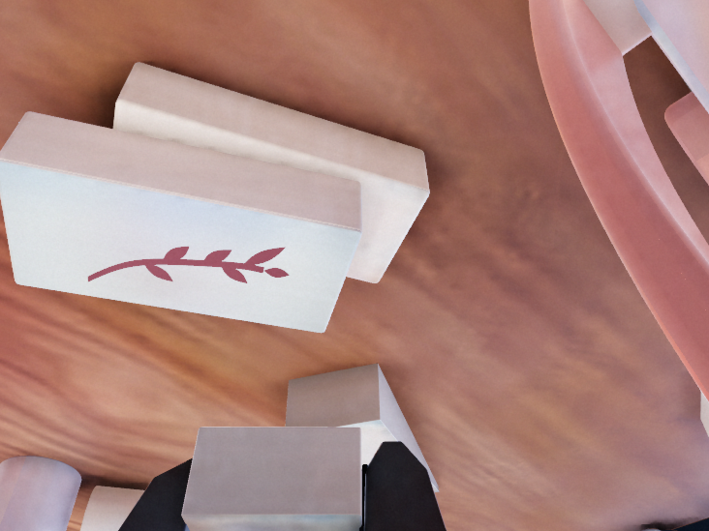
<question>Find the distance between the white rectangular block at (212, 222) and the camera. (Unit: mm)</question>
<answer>About 110mm.</answer>
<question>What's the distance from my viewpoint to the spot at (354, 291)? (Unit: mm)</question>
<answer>About 167mm.</answer>
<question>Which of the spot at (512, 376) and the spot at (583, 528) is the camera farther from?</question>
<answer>The spot at (583, 528).</answer>
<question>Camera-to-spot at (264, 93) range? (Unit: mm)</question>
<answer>About 124mm.</answer>
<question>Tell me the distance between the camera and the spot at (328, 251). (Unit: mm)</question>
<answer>About 115mm.</answer>
